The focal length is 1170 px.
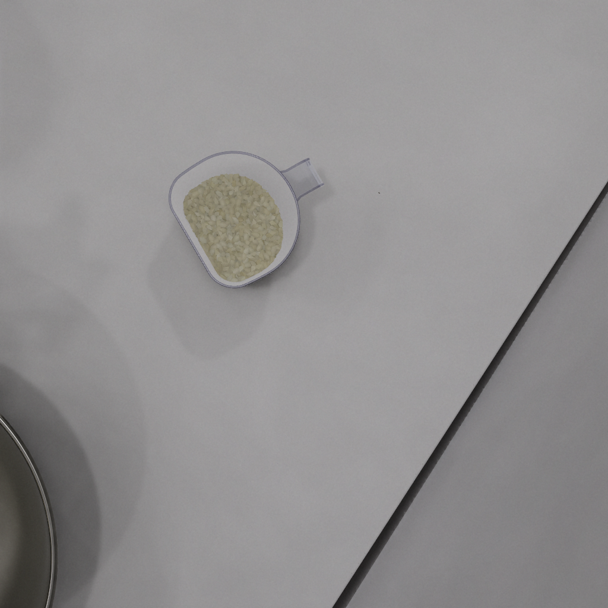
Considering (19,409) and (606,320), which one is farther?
(19,409)

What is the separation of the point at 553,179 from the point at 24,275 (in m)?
0.322

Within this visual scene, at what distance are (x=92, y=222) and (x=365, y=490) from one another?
228 mm

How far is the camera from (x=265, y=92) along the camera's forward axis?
699mm

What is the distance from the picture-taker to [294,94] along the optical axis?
70.1 centimetres

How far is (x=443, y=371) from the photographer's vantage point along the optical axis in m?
0.707

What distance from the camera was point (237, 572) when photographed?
69.5cm

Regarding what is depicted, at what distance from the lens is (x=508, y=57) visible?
71.2cm

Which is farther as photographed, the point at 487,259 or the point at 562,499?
the point at 487,259

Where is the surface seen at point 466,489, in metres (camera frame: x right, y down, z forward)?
(0.087, 0.099, 0.624)

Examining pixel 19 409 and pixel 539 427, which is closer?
pixel 539 427

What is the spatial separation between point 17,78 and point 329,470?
296mm

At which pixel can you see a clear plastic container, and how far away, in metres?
[281, 183], 0.634 metres

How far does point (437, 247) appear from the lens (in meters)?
0.707

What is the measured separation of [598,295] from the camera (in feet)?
2.016

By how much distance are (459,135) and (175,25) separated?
183 millimetres

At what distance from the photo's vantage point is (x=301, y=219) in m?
0.700

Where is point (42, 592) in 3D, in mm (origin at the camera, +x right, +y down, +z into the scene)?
(-138, 153, 619)
